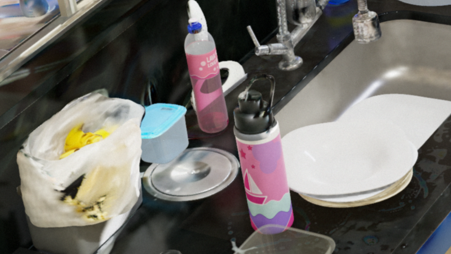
[INFO] grip width for the pink bottle located at [200, 64] (centimetres): 6
[INFO] distance from camera to the pink water bottle located at [271, 171] (centimetres): 250
